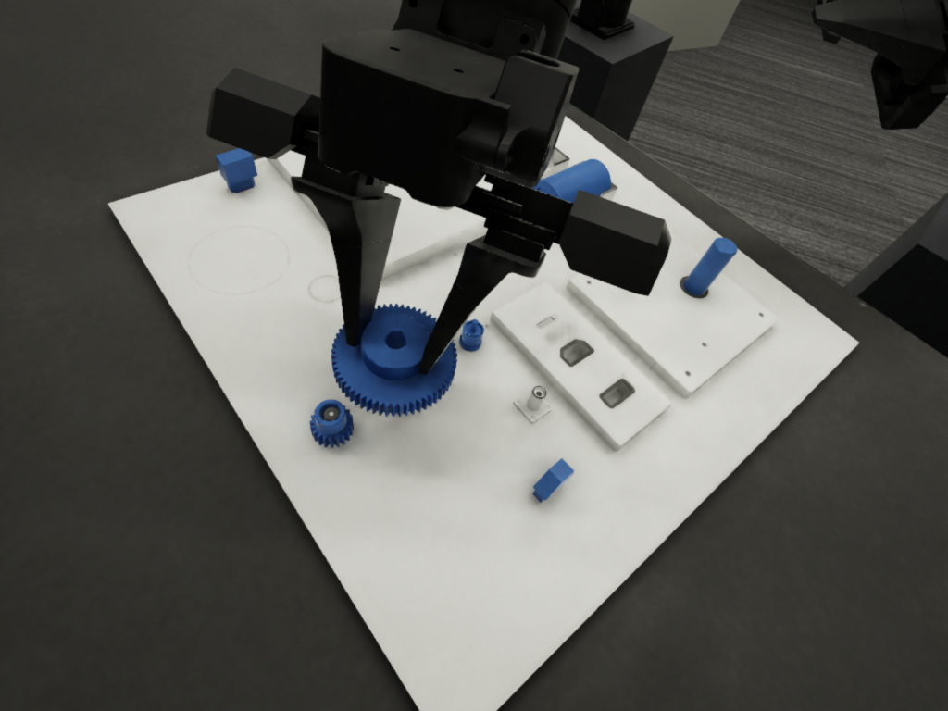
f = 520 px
**Now determine: the blue peg or the small blue block at [541, 490], which is farther from the camera?**
the blue peg

**Give the depth of the blue gear at [344, 425] relative to the camera. I need it in metres.**
I'd estimate 0.273 m.

**For the log: distance between the blue gear at [344, 425] and the small blue block at [541, 490]? I need it in metres.**
That's roughly 0.108 m.

**Not the length, the width: how wide is the blue gear at [344, 425]? I need it in metres.**
Roughly 0.022 m.

